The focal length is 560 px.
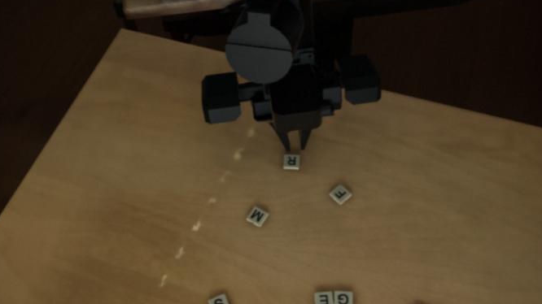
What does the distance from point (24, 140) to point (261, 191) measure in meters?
1.188

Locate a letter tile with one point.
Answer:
(343, 194)

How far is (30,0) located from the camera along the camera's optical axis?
6.275 feet

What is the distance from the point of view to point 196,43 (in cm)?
177.0

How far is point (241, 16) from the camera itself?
473 mm

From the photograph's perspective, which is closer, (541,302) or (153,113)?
(541,302)

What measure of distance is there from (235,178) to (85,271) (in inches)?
7.60

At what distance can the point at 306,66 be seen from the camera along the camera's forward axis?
21.57 inches

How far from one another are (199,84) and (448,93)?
1.071 m

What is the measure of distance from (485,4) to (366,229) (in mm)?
1423

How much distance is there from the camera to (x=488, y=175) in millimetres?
644

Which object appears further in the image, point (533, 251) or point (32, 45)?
point (32, 45)

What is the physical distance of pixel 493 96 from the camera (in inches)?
63.10

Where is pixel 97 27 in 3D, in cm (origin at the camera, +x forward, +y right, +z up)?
(183.0, -56.4, 40.5)

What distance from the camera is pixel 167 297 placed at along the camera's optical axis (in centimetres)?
59.1

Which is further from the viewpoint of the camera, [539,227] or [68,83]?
[68,83]

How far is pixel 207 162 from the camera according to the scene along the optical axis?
2.210ft

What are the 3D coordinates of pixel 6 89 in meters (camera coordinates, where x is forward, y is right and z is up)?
(1.713, -0.799, 0.189)
